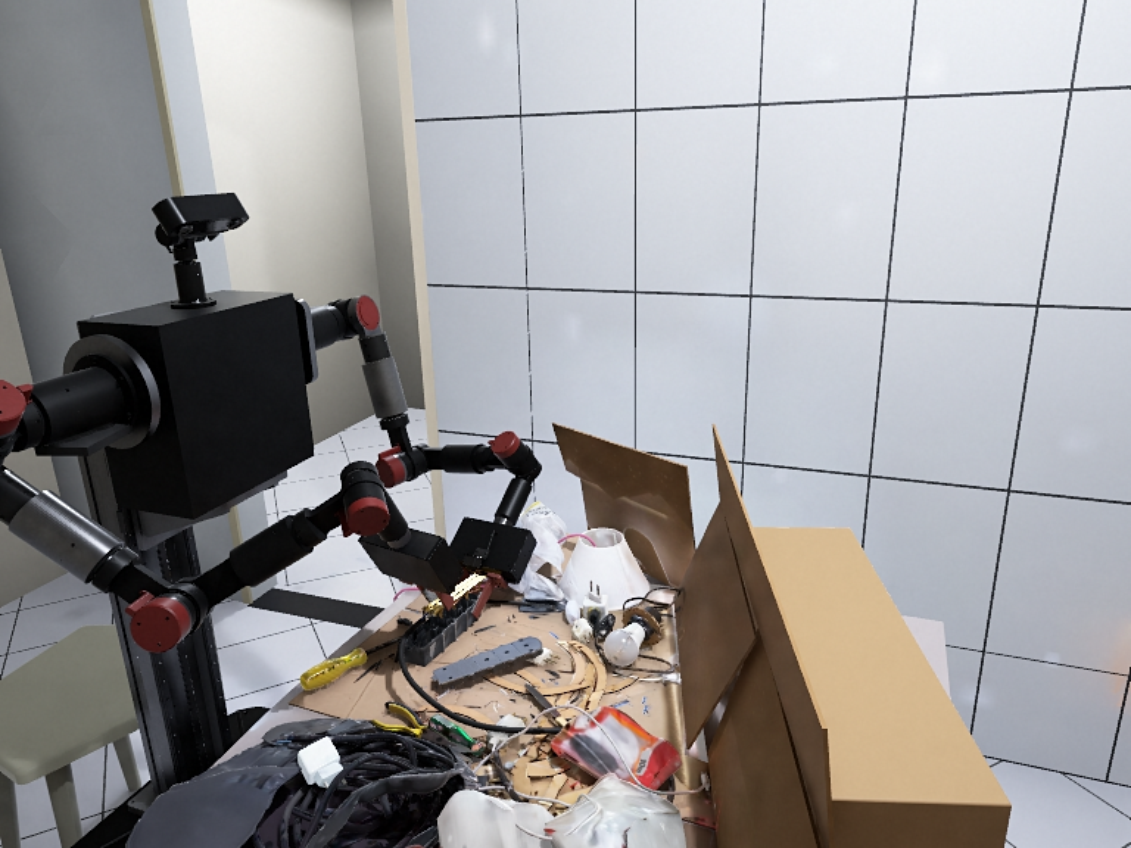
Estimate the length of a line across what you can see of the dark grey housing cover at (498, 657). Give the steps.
True size ≈ 17.4 cm
Endpoints: (437, 681), (541, 642)
Apparent size = √((541 - 437)² + (681 - 642)²) = 111 px
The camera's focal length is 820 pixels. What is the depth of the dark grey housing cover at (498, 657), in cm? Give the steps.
Depth = focal length · true size / apparent size = 820 · 17.4 / 111 = 128.5 cm
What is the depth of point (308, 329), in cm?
144.8
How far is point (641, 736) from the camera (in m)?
1.057
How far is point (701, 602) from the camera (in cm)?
126.0
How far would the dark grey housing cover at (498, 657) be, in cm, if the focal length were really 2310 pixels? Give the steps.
Depth = focal length · true size / apparent size = 2310 · 17.4 / 111 = 362.1 cm
